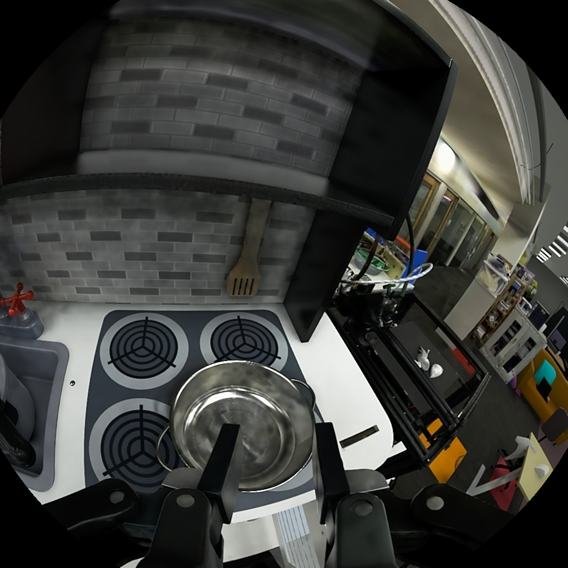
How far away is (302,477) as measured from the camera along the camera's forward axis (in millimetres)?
163

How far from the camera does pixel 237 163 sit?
0.557ft

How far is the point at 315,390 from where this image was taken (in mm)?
256

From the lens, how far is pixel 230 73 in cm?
14.8

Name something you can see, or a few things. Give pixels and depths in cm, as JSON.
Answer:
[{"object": "black open-frame printer", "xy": [361, 309], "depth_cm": 41.4}, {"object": "wooden spatula", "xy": [252, 239], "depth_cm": 26.8}]

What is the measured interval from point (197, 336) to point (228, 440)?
0.228 metres

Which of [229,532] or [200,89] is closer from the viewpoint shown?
[200,89]

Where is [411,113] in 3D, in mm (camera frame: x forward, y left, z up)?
(135, -112, 149)

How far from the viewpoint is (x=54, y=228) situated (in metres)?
0.167

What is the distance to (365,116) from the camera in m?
0.188

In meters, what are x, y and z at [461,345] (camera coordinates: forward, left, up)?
(0.496, -0.513, -0.177)

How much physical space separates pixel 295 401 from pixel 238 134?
0.273m

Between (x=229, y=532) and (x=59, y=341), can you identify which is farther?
(x=229, y=532)

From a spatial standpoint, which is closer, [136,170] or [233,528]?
[136,170]

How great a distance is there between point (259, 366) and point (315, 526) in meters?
0.294

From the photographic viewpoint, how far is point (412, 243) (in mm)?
369

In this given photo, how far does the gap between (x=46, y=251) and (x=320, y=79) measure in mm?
395

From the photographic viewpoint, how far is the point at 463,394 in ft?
1.528
